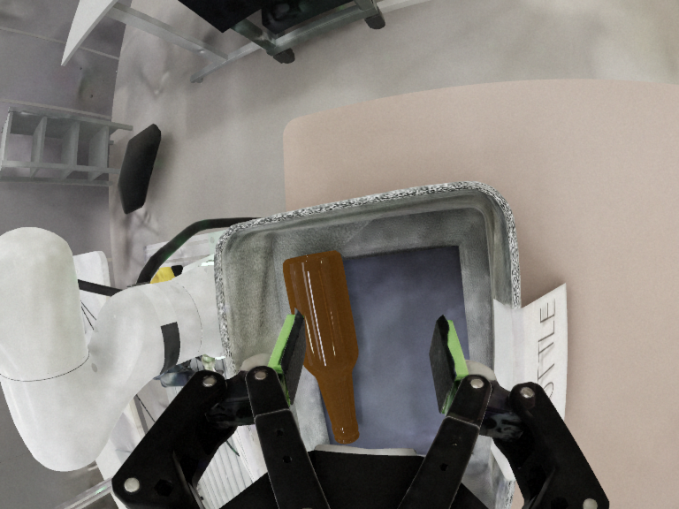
which farther the spot at x=331, y=140 vs the spot at x=23, y=322: The spot at x=331, y=140.
estimated depth of the brown glass bottle at x=331, y=353: 10.5 inches.
closest between the spot at x=591, y=459 and the spot at x=512, y=421: The spot at x=512, y=421.
the spot at x=220, y=136 z distance from camera: 60.5 inches.
the spot at x=206, y=82 to the spot at x=380, y=467 depth separation: 58.8 inches.
